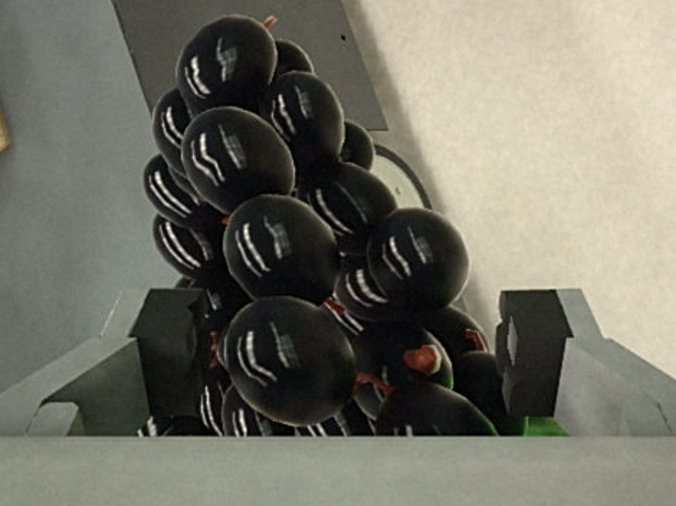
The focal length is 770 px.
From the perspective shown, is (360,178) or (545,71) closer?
(360,178)

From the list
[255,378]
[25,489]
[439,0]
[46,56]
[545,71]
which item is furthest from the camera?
[439,0]

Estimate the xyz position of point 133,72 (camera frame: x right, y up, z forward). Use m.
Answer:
(-0.203, 0.179, 0.761)

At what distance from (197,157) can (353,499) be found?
0.081 m

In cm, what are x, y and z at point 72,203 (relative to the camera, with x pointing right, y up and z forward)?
(-28.9, 5.4, 84.6)

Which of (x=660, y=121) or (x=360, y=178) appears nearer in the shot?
(x=360, y=178)

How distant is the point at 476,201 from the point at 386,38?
0.932ft

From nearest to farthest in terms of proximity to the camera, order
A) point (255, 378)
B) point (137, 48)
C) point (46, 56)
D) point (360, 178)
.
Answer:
1. point (255, 378)
2. point (360, 178)
3. point (137, 48)
4. point (46, 56)

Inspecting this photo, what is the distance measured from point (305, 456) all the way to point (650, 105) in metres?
0.923

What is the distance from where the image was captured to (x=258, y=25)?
176mm

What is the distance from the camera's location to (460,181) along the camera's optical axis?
108.1cm

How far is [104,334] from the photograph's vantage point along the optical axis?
0.131m

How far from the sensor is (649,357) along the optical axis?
0.947 metres

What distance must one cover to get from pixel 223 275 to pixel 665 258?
811 mm

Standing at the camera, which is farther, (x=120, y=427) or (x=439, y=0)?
(x=439, y=0)

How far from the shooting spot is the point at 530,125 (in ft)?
3.307

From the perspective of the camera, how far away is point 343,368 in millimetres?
131

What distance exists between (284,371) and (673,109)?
892 millimetres

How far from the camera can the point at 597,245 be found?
971mm

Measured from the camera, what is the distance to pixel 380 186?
0.579ft

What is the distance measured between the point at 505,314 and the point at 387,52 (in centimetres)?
104.1

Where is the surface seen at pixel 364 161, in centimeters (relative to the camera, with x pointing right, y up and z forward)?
(0.7, 2.2, 18.7)

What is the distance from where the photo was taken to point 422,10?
1.088 meters
